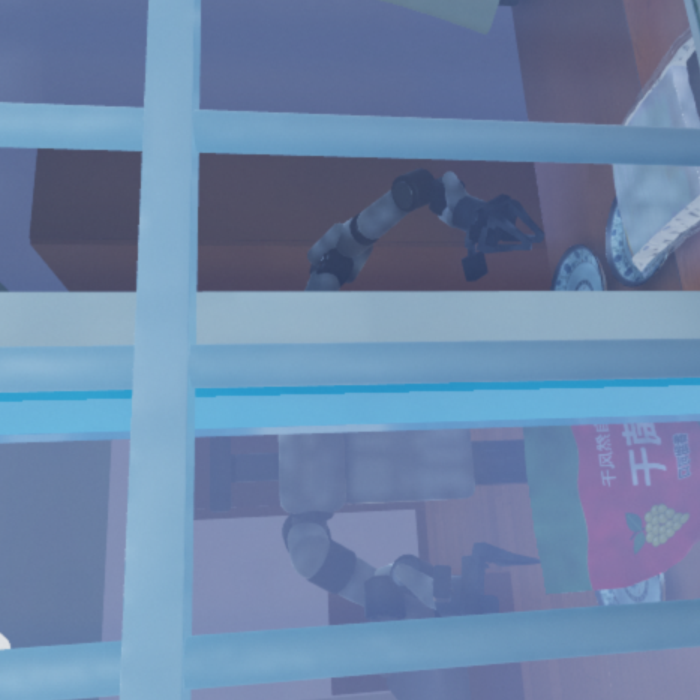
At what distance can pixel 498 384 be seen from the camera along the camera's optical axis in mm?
369

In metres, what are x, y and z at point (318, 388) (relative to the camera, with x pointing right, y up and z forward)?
(-0.019, -0.024, 0.357)

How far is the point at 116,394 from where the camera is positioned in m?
0.344

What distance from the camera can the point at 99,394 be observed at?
343mm

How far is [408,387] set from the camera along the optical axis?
0.363 metres

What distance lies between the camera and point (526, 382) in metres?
0.371

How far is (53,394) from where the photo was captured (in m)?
0.340

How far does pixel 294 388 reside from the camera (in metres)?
0.355

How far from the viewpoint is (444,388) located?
1.197 ft

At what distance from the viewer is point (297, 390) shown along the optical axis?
355mm
